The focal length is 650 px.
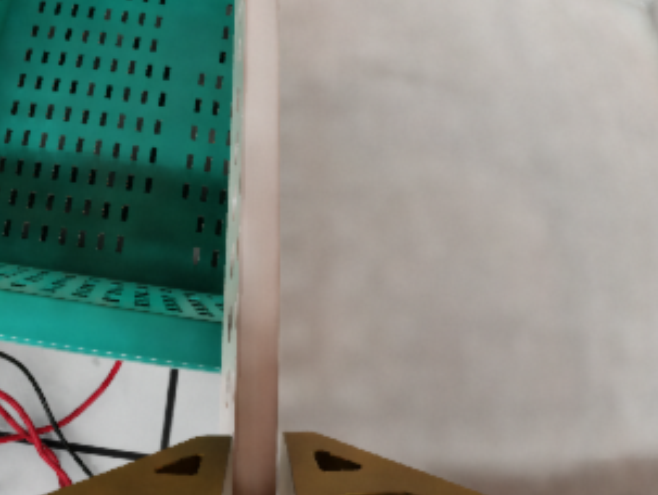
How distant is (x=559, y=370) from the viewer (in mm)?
192

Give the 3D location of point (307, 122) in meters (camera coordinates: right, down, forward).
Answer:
(-0.006, -0.037, 0.192)

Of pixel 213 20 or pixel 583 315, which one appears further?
pixel 213 20

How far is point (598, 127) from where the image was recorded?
0.23 metres

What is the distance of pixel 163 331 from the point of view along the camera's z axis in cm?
18.6

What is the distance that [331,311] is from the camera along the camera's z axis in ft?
0.57

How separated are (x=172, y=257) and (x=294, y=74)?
5.11 inches

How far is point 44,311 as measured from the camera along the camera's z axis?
0.17 meters

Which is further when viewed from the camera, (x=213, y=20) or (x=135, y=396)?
(x=213, y=20)

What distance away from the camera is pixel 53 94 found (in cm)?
29.2

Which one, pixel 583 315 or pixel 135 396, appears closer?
pixel 583 315

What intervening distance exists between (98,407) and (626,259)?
232 mm

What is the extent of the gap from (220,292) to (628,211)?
0.18 meters

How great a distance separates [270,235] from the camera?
0.09 meters

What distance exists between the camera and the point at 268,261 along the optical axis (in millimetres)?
87

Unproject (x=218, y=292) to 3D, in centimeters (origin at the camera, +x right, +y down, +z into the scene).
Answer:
(-5.1, 2.1, 29.7)

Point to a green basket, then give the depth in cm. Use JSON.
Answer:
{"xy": [157, 315], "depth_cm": 18.7}

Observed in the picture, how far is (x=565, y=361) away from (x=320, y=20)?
0.13m
